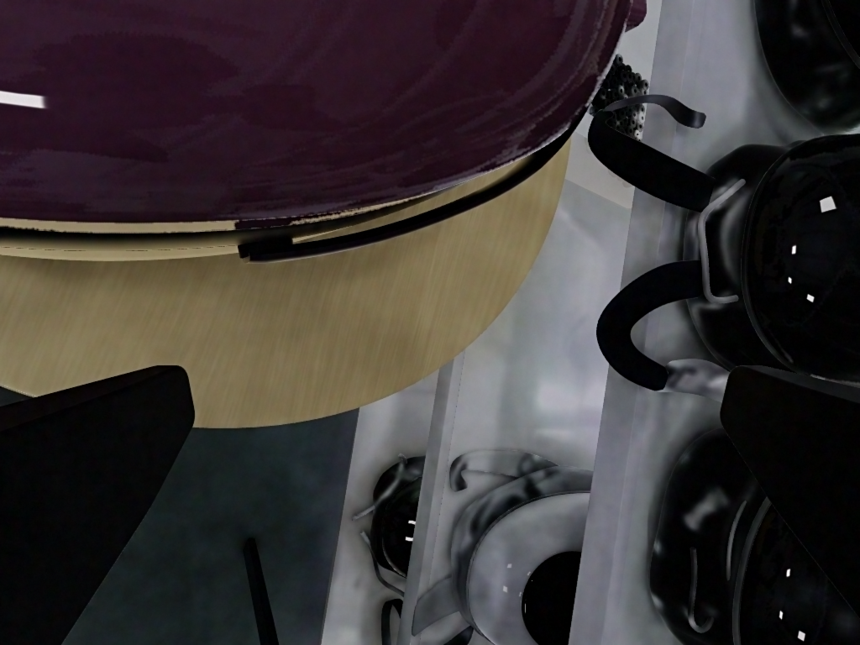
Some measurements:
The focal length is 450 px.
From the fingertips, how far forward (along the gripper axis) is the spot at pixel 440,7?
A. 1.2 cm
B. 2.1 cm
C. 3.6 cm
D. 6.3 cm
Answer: D
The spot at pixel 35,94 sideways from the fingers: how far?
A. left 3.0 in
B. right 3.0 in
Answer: A
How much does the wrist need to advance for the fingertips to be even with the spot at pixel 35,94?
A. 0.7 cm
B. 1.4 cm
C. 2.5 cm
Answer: C
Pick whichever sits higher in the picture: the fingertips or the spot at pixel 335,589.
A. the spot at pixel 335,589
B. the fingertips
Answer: B
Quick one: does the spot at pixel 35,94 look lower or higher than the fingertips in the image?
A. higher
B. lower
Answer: A
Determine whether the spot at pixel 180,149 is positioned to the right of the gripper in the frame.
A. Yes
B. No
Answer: B
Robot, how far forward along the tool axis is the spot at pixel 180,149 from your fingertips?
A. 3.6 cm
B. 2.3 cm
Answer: A
